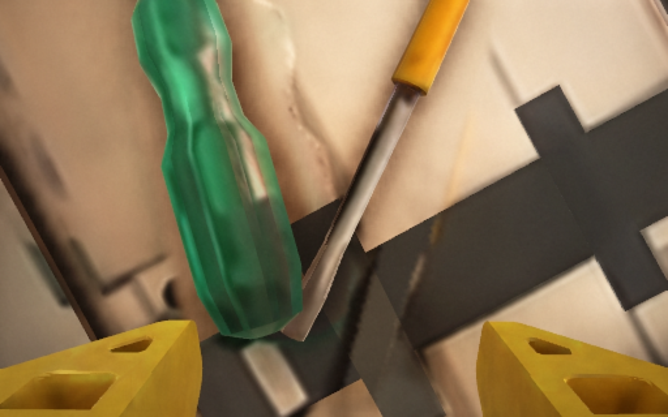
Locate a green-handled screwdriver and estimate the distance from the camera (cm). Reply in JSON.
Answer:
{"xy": [248, 220], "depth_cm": 13.2}

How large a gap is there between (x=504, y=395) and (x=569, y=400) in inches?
0.75

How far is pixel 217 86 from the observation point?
0.459 feet

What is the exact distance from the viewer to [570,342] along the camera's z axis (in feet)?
0.296

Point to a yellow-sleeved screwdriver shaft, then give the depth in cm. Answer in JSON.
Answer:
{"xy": [435, 17], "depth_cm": 14.8}

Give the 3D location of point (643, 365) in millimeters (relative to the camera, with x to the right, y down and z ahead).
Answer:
(43, 22, 82)

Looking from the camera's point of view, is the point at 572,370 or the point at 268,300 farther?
the point at 268,300

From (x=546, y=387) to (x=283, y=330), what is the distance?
8.4cm

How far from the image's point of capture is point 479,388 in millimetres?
105

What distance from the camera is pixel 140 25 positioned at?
0.456 ft

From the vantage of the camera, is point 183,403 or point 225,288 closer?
point 183,403

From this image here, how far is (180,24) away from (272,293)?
0.211 feet

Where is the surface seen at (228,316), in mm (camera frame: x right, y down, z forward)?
(-23, 24, 134)

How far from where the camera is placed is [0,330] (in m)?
0.150

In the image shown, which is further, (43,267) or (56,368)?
(43,267)

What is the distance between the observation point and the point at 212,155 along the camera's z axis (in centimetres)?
13.2

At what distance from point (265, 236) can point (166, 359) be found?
51mm

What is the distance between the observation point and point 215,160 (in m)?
0.132

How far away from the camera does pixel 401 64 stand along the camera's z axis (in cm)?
15.0
